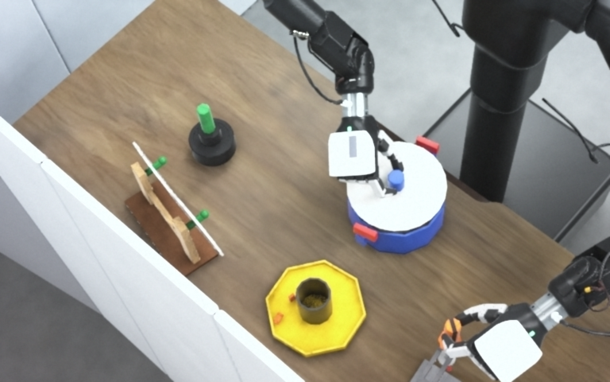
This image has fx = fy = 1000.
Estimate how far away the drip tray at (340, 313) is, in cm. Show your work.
Physical size ≈ 17.7 cm
Edges: (270, 318), (362, 298)
Size in the image = √((362 − 270)² + (318 − 298)²) = 94 px
Distance = focal length × physical size ÷ size in the image = 1000 × 17.7 ÷ 94 = 188.3 cm
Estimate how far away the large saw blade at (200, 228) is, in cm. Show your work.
Physical size ≈ 15.8 cm
Edges: (168, 188), (222, 255)
Size in the image = √((222 − 168)² + (255 − 188)²) = 86 px
Distance = focal length × physical size ÷ size in the image = 1000 × 15.8 ÷ 86 = 183.7 cm
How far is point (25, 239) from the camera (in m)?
2.466
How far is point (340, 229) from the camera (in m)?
1.957
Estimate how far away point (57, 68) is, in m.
2.644
